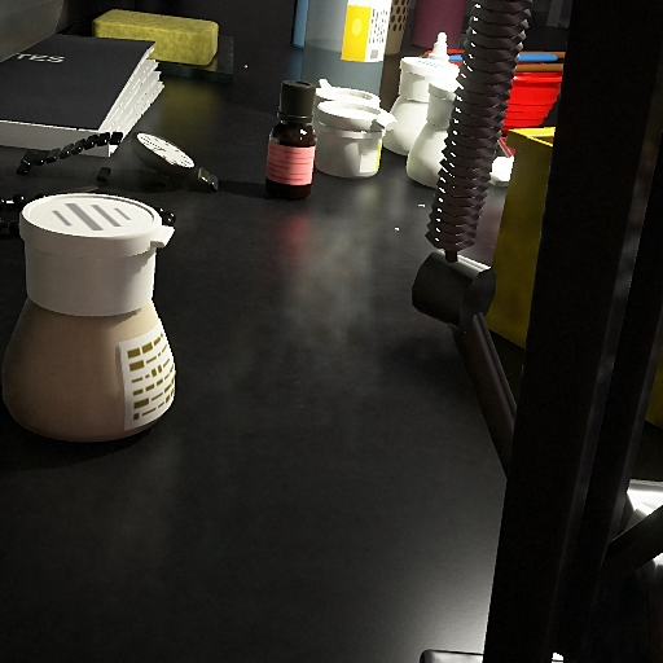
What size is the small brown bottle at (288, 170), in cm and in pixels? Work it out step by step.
Physical size: about 4.0 cm
Edges: (286, 199), (294, 123)
Apparent size = sqrt((294 - 286)^2 + (199 - 123)^2) = 76 px
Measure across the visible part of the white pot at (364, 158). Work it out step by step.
Physical size: about 2.8 cm
Edges: (343, 177), (350, 130)
Apparent size = sqrt((350 - 343)^2 + (177 - 130)^2) = 48 px
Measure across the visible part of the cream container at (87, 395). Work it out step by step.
Physical size: about 3.6 cm
Edges: (87, 442), (88, 315)
Apparent size = sqrt((88 - 87)^2 + (442 - 315)^2) = 127 px
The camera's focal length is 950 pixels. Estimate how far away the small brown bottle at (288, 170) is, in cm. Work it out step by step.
Distance = focal length * physical size / apparent size = 950 * 4.0 / 76 = 50.0 cm
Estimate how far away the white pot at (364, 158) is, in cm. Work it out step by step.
Distance = focal length * physical size / apparent size = 950 * 2.8 / 48 = 55.4 cm
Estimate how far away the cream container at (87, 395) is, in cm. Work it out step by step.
Distance = focal length * physical size / apparent size = 950 * 3.6 / 127 = 26.9 cm
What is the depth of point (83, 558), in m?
0.227
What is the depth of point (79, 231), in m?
0.253
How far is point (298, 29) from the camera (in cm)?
99.4
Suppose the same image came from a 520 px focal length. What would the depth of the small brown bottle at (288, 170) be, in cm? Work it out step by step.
Distance = focal length * physical size / apparent size = 520 * 4.0 / 76 = 27.4 cm
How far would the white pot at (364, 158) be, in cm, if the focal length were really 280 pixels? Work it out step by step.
Distance = focal length * physical size / apparent size = 280 * 2.8 / 48 = 16.3 cm
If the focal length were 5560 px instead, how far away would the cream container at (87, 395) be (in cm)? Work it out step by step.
Distance = focal length * physical size / apparent size = 5560 * 3.6 / 127 = 157.6 cm
